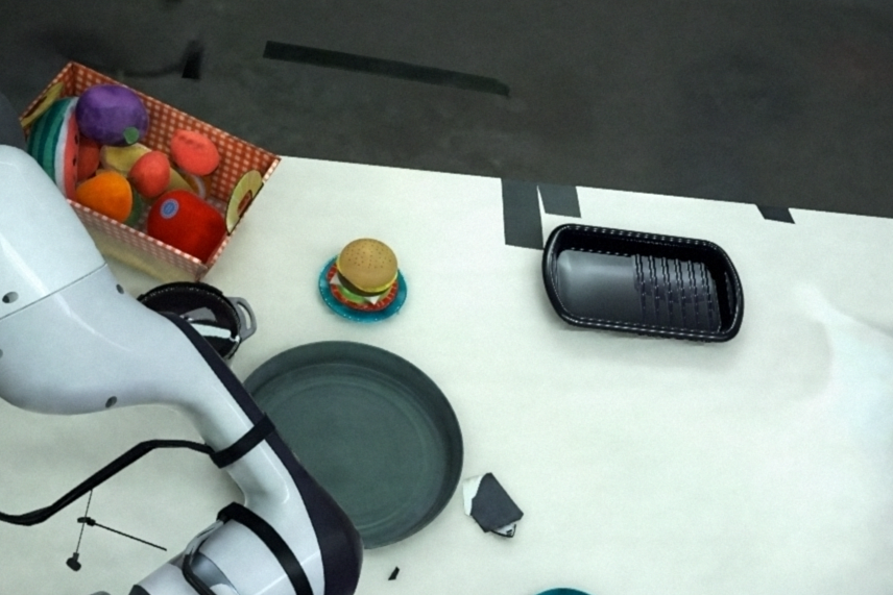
Query: Looking at the purple plush toy near x=127, y=121, how wide is it? Use a full sentence.
Result: Edge to edge, the purple plush toy near x=127, y=121 spans 0.08 meters.
Query: How much does the black baking tray near x=618, y=272 measure along its longest side? Use a full sentence.
Result: The longest side of the black baking tray near x=618, y=272 is approximately 0.25 meters.
Query: camera to the black baking tray near x=618, y=272 distance pls
Use a full sentence.
Result: From where the picture was taken, the black baking tray near x=618, y=272 is about 1.82 meters away.
